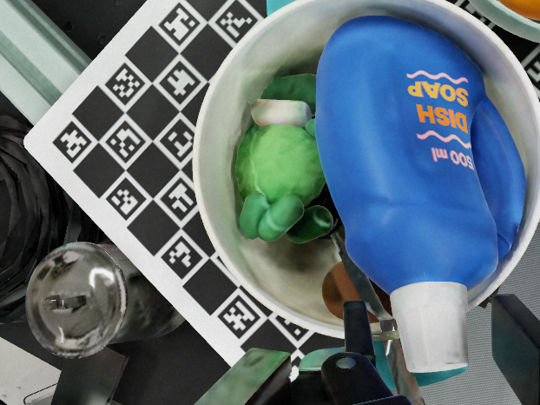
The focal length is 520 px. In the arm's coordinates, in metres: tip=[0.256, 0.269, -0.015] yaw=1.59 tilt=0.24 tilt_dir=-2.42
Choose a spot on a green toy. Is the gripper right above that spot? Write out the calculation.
Green toy: at (282, 179)
Where the gripper would land: (427, 321)
Gap right in the picture ≈ -0.054 m
Gap up in the picture ≈ 0.051 m
Picture right, in the arm's axes = (cos(yaw), sin(yaw)) = (cos(1.59), sin(1.59)) = (-0.019, 1.000)
Picture up, in the arm's axes = (-sin(yaw), cos(yaw)) = (-1.000, -0.019)
Move = gap right · picture right + gap up · picture up = -0.054 · (-0.019, 1.000) + 0.051 · (-1.000, -0.019) = (-0.050, -0.055) m
New position = tip + move = (0.256, 0.269) + (-0.050, -0.055) = (0.206, 0.214) m
Distance to move = √((-0.050)² + (-0.055)²) = 0.074 m
Lined up (within 0.02 m)? 0.074 ≥ 0.02, so no
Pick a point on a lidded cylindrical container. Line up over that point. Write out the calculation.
Lidded cylindrical container: at (67, 277)
Where the gripper would land: (427, 321)
Gap right in the picture ≈ -0.169 m
Gap up in the picture ≈ 0.010 m
Picture right, in the arm's axes = (cos(yaw), sin(yaw)) = (cos(1.59), sin(1.59)) = (-0.019, 1.000)
Picture up, in the arm's axes = (-sin(yaw), cos(yaw)) = (-1.000, -0.019)
Move = gap right · picture right + gap up · picture up = -0.169 · (-0.019, 1.000) + 0.010 · (-1.000, -0.019) = (-0.007, -0.169) m
New position = tip + move = (0.256, 0.269) + (-0.007, -0.169) = (0.249, 0.100) m
Distance to move = √((-0.007)² + (-0.169)²) = 0.169 m
Already lined up (within 0.02 m)? 0.169 ≥ 0.02, so no
